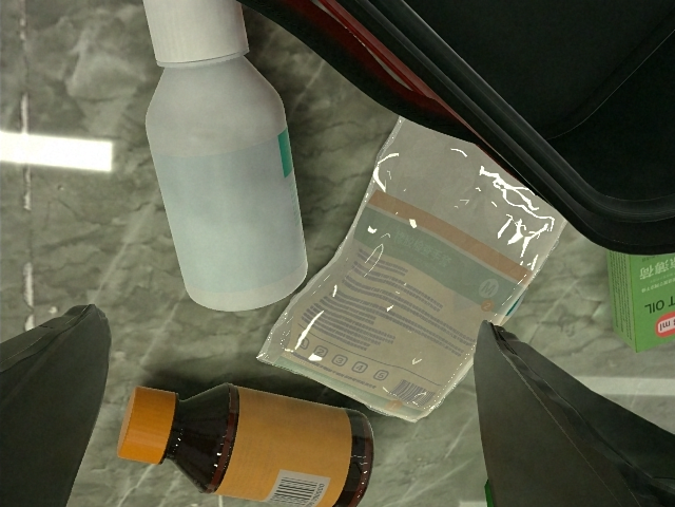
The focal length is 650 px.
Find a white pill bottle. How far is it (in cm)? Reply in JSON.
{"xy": [251, 222], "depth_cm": 20.5}
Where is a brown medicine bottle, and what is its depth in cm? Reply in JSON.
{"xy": [292, 439], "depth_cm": 25.8}
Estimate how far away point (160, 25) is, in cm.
18.6
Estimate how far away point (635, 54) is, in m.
0.243
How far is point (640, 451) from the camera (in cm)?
8.2
